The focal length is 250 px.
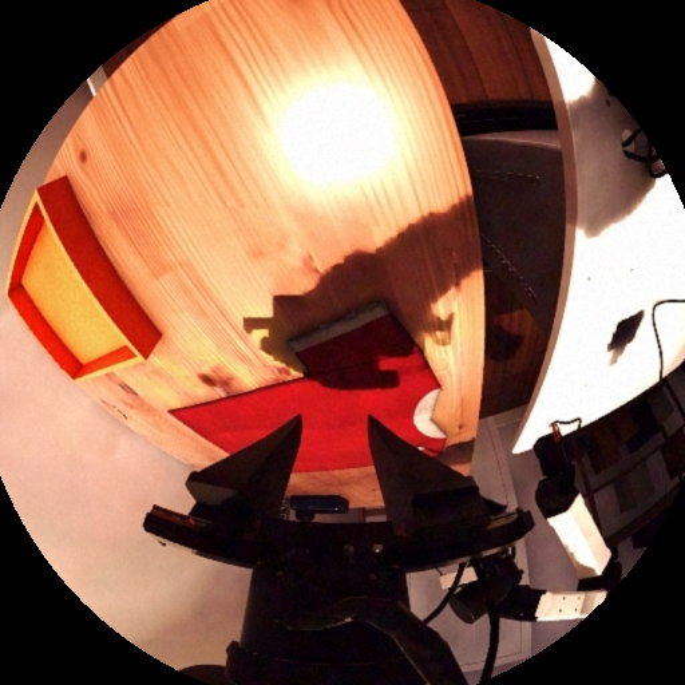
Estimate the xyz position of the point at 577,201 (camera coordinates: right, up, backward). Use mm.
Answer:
(171, 103, -106)

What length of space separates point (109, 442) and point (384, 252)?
703 millimetres

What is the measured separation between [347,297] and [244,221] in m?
0.098

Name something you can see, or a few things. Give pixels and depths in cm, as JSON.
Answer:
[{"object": "box", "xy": [60, 311], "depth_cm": 19.5}]

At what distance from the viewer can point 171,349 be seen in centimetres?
24.6

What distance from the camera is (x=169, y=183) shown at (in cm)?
12.7

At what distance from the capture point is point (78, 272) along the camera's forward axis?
127 mm

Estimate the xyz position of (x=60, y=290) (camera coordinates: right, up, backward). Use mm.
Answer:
(-362, 66, -173)

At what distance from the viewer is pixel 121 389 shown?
0.323 metres

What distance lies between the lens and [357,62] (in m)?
0.080

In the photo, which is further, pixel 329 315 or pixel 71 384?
pixel 71 384

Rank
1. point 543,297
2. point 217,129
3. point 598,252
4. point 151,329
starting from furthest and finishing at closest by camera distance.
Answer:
point 543,297
point 151,329
point 598,252
point 217,129

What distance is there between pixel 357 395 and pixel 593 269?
28.1 centimetres

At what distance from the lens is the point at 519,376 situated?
1.449 meters

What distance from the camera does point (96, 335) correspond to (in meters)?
0.226

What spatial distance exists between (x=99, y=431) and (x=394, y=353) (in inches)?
26.43

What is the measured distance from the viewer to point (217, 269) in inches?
7.09

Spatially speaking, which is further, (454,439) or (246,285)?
(454,439)
